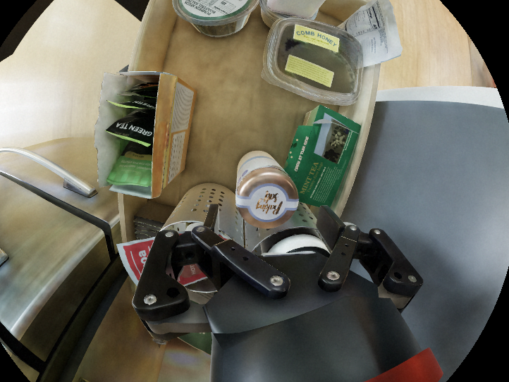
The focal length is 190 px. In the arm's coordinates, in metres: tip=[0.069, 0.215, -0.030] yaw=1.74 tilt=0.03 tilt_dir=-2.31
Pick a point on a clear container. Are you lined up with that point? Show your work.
Clear container: at (303, 48)
Where the gripper would land: (265, 199)
Offset right in the image ~ 0.054 m
Offset up in the image ~ 0.184 m
Image right, in the arm's axes = (cos(yaw), sin(yaw)) = (cos(1.74), sin(1.74)) = (-0.168, 0.986)
Image up, in the arm's axes = (-sin(yaw), cos(yaw)) = (-0.986, -0.168)
Move = offset right * image right + offset up * image up = 0.054 * (-0.168, 0.986) + 0.184 * (-0.986, -0.168) = (-0.190, 0.022) m
Goal = tip + move = (0.069, 0.215) + (-0.190, 0.022) = (-0.121, 0.237) m
Distance to move = sqrt((-0.190)**2 + 0.022**2) = 0.191 m
Lined up (within 0.02 m)? 0.191 >= 0.02, so no
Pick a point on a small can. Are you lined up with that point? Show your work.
Small can: at (260, 207)
Where the gripper would land: (265, 199)
Offset right in the image ~ -0.004 m
Offset up in the image ~ -0.008 m
Image right, in the arm's axes = (cos(yaw), sin(yaw)) = (cos(1.74), sin(1.74)) = (-0.168, 0.986)
Image up, in the arm's axes = (-sin(yaw), cos(yaw)) = (-0.986, -0.168)
Move = offset right * image right + offset up * image up = -0.004 * (-0.168, 0.986) + (-0.008) * (-0.986, -0.168) = (0.009, -0.003) m
Goal = tip + move = (0.069, 0.215) + (0.009, -0.003) = (0.078, 0.212) m
Distance to move = sqrt(0.009**2 + (-0.003)**2) = 0.009 m
Lined up (within 0.02 m)? 0.009 < 0.02, so yes
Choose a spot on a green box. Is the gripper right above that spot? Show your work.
Green box: at (318, 161)
Where the gripper would land: (265, 199)
Offset right in the image ~ 0.072 m
Offset up in the image ~ 0.032 m
Image right, in the arm's axes = (cos(yaw), sin(yaw)) = (cos(1.74), sin(1.74)) = (-0.168, 0.986)
Image up, in the arm's axes = (-sin(yaw), cos(yaw)) = (-0.986, -0.168)
Move = offset right * image right + offset up * image up = 0.072 * (-0.168, 0.986) + 0.032 * (-0.986, -0.168) = (-0.044, 0.066) m
Goal = tip + move = (0.069, 0.215) + (-0.044, 0.066) = (0.025, 0.281) m
Distance to move = sqrt((-0.044)**2 + 0.066**2) = 0.079 m
Lined up (within 0.02 m)? 0.079 >= 0.02, so no
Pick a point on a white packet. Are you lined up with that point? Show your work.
White packet: at (370, 34)
Where the gripper would land: (265, 199)
Offset right in the image ~ 0.150 m
Offset up in the image ~ 0.228 m
Image right, in the arm's axes = (cos(yaw), sin(yaw)) = (cos(1.74), sin(1.74)) = (-0.168, 0.986)
Image up, in the arm's axes = (-sin(yaw), cos(yaw)) = (-0.986, -0.168)
Move = offset right * image right + offset up * image up = 0.150 * (-0.168, 0.986) + 0.228 * (-0.986, -0.168) = (-0.250, 0.110) m
Goal = tip + move = (0.069, 0.215) + (-0.250, 0.110) = (-0.181, 0.325) m
Distance to move = sqrt((-0.250)**2 + 0.110**2) = 0.273 m
Lined up (within 0.02 m)? 0.273 >= 0.02, so no
